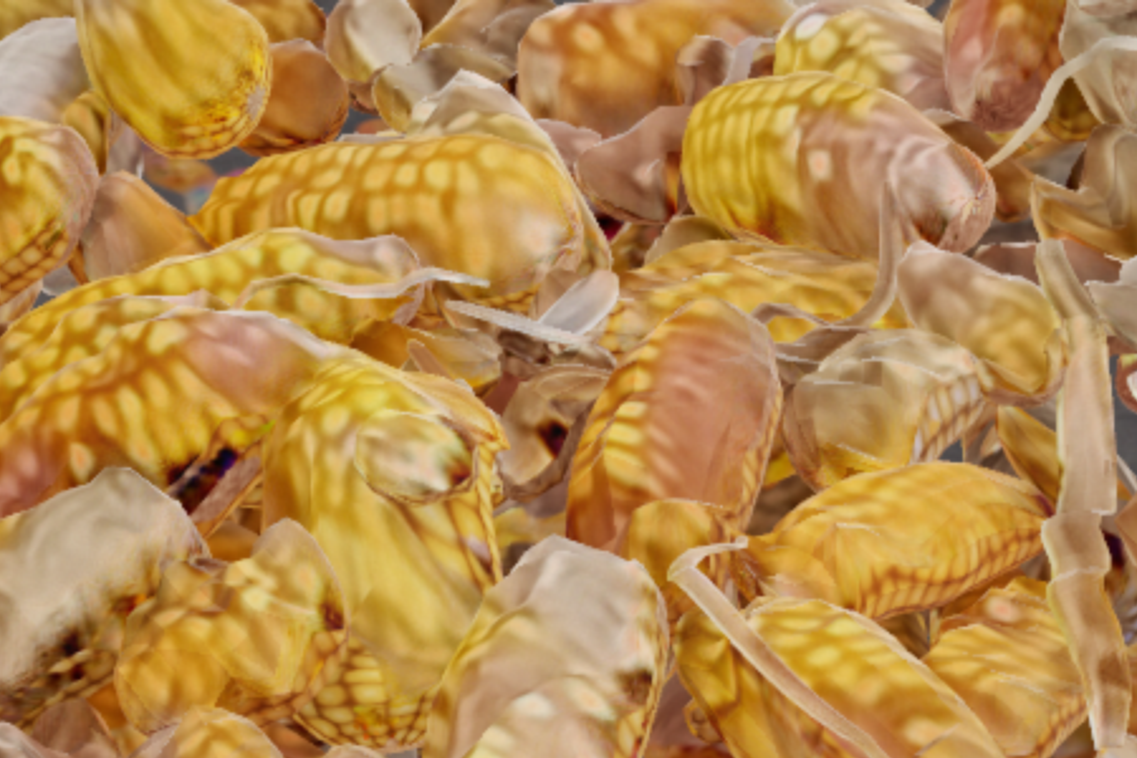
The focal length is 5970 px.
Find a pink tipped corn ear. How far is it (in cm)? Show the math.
Pixel: (744, 137)
Edge pixels: (825, 252), (855, 80)
Span in pixels = sqrt((855 - 825)^2 + (252 - 80)^2) = 175 px
Physical span: about 3.3 cm
Distance from the camera = focal length * physical span / span in pixels = 5970 * 3.3 / 175 = 112.6 cm
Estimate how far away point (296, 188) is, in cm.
114.3
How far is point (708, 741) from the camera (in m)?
1.05
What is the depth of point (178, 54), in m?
1.17
